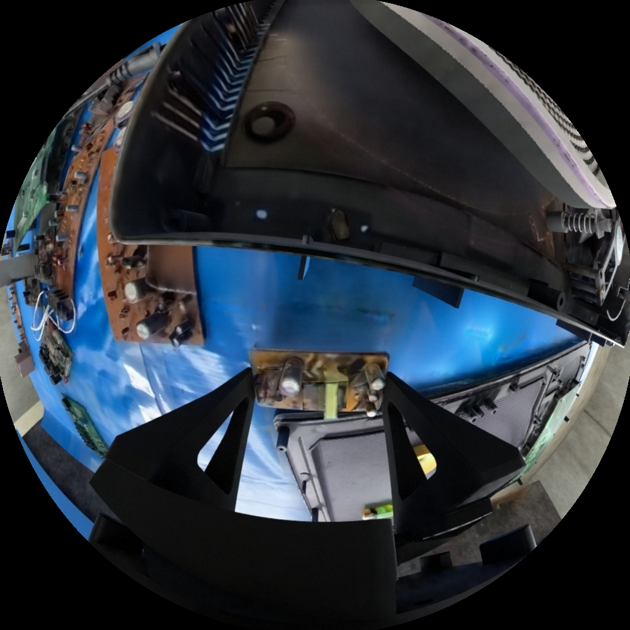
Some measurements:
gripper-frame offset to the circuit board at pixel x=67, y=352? left 276 millimeters, down 18 millimeters, forward 6 millimeters
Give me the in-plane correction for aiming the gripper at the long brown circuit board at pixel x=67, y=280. left 223 millimeters, up 58 millimeters
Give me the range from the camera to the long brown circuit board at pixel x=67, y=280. ~106 millimeters
